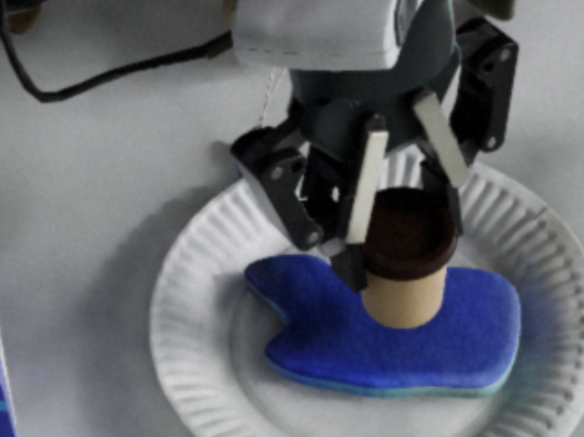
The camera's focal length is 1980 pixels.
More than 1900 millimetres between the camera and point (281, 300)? No
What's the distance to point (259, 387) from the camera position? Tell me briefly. Close to 977 millimetres.
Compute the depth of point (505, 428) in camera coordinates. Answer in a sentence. The camera is 950 millimetres from point (505, 428).
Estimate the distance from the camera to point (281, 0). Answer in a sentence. I'd estimate 756 millimetres.
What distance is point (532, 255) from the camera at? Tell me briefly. 1010 millimetres, roughly.
